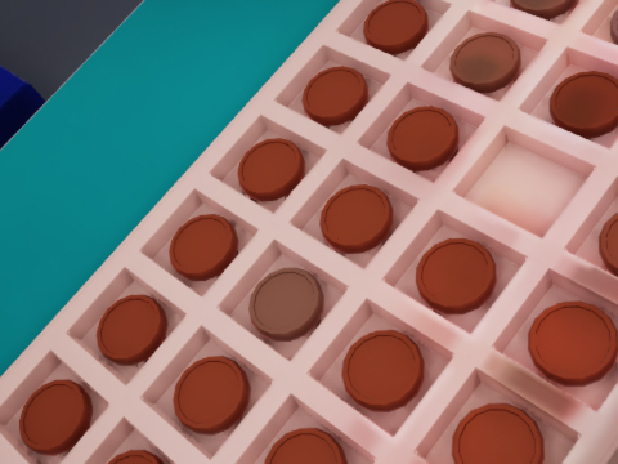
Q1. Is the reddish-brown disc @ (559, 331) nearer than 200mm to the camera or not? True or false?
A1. False

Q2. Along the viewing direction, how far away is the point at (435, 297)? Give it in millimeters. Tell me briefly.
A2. Close to 479mm.

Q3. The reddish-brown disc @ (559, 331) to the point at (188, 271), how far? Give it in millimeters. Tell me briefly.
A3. About 227mm, straight-line.

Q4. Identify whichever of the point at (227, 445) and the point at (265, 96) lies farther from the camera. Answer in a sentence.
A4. That would be the point at (265, 96).

